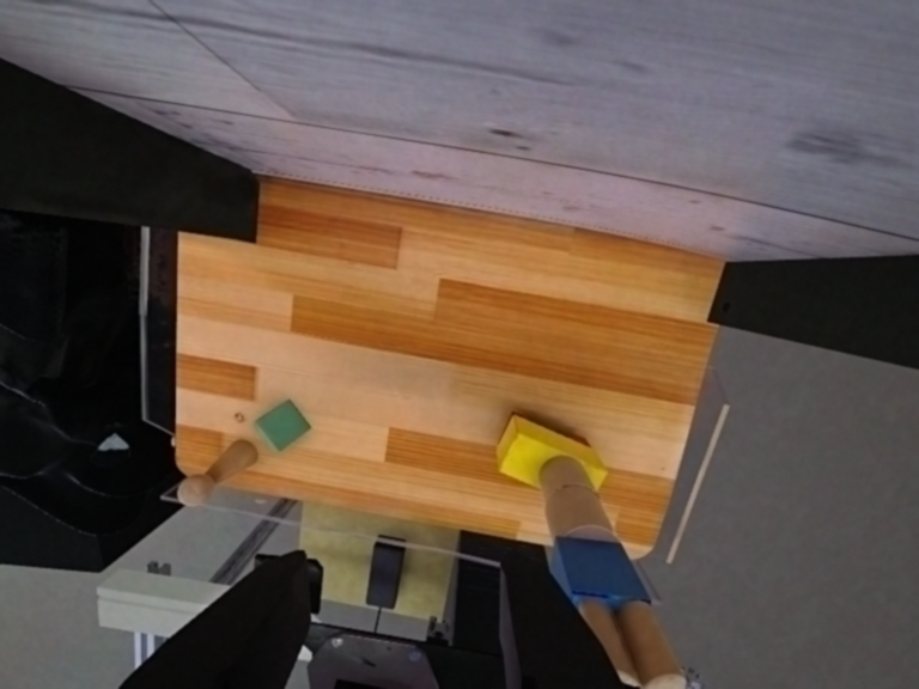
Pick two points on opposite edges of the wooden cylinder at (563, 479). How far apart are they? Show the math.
True size ≈ 3.0 cm
Endpoints: (538, 479), (590, 480)
Apparent size = √((590 − 538)² + (480 − 479)²) = 52 px
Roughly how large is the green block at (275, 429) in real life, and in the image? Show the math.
True size ≈ 3.3 cm
Endpoints: (263, 439), (298, 412)
Apparent size = √((298 − 263)² + (439 − 412)²) = 44 px
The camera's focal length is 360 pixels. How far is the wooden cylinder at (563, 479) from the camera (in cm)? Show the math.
Distance from the camera = focal length × true size ÷ apparent size = 360 × 3.0 ÷ 52 = 20.8 cm
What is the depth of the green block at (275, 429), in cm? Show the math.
Distance from the camera = focal length × true size ÷ apparent size = 360 × 3.3 ÷ 44 = 27.0 cm
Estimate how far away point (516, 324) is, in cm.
25.9
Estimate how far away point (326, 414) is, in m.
0.28
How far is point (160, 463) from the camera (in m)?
0.41
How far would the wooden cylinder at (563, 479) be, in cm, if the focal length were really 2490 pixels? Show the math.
Distance from the camera = focal length × true size ÷ apparent size = 2490 × 3.0 ÷ 52 = 143.7 cm
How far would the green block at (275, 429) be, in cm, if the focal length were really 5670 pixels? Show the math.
Distance from the camera = focal length × true size ÷ apparent size = 5670 × 3.3 ÷ 44 = 425.2 cm
